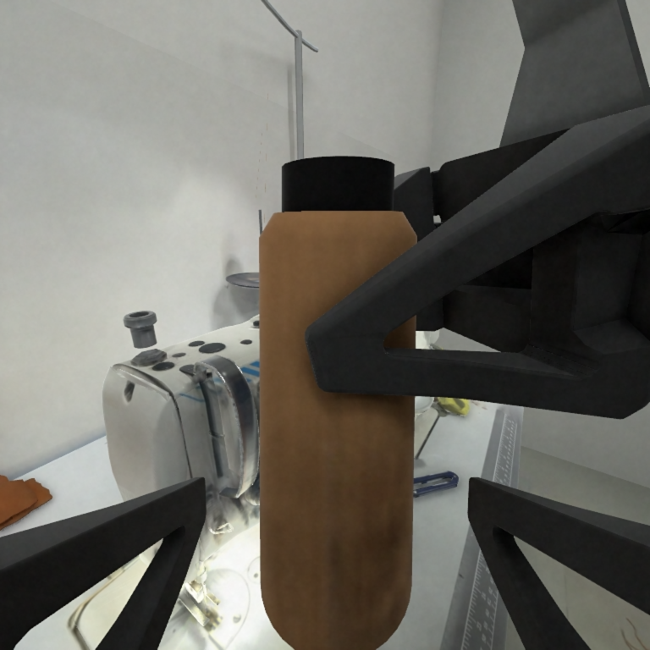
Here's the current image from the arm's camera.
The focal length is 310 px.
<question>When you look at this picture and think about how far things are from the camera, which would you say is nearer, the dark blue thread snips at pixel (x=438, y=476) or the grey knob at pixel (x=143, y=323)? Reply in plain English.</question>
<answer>I'd say the grey knob.</answer>
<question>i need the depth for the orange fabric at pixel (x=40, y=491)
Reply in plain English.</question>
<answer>It's about 35.5 cm away.</answer>
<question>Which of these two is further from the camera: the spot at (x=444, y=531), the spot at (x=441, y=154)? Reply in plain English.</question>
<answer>The spot at (x=441, y=154), I'd say.</answer>
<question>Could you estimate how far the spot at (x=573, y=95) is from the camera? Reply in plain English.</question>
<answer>Somewhere near 9.2 cm.</answer>
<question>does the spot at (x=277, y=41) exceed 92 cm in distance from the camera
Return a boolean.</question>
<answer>false</answer>
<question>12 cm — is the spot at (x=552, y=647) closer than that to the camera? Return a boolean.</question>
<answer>true</answer>
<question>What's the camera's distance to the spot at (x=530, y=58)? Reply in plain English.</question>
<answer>Roughly 10.0 cm.</answer>
